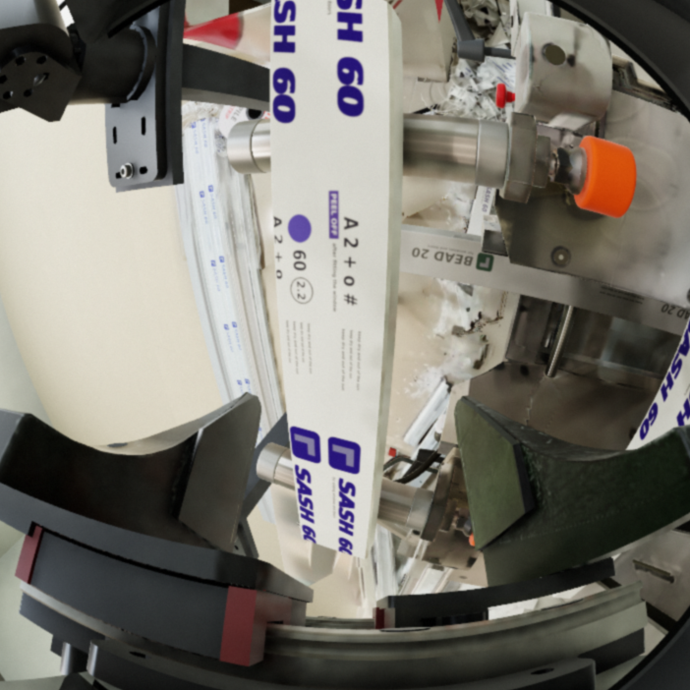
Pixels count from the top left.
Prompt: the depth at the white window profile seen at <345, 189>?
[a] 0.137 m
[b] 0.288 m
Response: a

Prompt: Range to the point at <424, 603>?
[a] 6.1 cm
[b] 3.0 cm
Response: a

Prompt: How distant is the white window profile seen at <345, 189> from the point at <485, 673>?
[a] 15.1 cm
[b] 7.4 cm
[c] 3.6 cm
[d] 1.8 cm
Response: a

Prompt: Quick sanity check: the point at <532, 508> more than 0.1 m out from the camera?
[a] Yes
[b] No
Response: b

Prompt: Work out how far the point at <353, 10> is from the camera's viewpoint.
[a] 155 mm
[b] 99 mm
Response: b

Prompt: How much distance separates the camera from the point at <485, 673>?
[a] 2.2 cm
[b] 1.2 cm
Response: a

